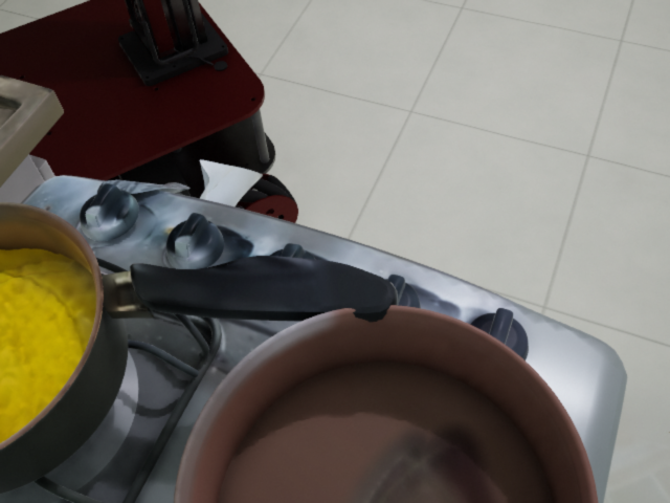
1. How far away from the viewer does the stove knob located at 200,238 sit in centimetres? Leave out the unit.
54.6
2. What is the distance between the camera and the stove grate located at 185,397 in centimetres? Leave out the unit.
48.6
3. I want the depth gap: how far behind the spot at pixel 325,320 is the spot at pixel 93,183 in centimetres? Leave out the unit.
22.8
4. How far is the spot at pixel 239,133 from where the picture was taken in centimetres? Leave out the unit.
162.7
